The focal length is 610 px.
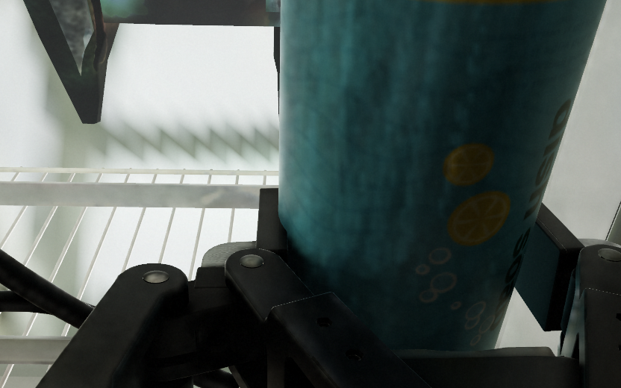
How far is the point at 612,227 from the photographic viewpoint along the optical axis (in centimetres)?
23.4

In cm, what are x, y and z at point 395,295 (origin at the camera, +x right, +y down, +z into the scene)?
(1.8, 2.1, 12.7)

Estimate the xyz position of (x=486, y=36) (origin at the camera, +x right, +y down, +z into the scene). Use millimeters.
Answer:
(27, -24, 94)

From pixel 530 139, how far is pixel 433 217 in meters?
0.02

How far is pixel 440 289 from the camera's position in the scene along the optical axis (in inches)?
4.95

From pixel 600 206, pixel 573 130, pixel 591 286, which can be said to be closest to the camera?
pixel 591 286

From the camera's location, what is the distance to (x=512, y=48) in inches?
3.76

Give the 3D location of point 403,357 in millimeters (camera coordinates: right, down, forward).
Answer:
(15, 27, 101)

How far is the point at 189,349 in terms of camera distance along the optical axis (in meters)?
0.12

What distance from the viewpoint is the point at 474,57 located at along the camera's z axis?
96mm

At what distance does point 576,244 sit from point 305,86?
0.235 ft

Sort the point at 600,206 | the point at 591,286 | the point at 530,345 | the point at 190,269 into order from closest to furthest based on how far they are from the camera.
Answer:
1. the point at 591,286
2. the point at 600,206
3. the point at 530,345
4. the point at 190,269

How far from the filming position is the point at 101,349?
94 mm

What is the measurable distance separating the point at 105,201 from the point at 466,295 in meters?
0.43

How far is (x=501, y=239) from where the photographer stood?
123 millimetres

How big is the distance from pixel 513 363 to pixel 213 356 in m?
0.06

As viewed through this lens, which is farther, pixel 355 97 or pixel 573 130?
pixel 573 130

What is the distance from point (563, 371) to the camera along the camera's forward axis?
3.83 inches

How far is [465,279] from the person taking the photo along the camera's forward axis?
126 millimetres

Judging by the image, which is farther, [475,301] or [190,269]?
[190,269]

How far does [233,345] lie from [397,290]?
0.04m

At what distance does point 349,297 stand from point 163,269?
0.132 feet
